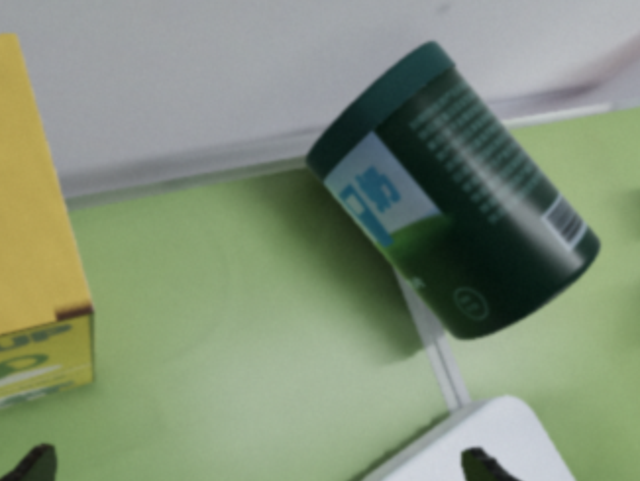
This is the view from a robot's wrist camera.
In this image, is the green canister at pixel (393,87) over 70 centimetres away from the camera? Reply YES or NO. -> NO.
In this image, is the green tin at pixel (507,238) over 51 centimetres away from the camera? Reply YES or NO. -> NO.
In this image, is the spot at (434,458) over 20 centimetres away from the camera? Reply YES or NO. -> YES.
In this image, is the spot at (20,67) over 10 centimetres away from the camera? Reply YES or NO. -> YES.
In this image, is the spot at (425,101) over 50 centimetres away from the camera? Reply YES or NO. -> NO.
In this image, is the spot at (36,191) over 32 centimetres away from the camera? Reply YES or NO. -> NO.
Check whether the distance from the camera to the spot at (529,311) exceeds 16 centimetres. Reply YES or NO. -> YES.
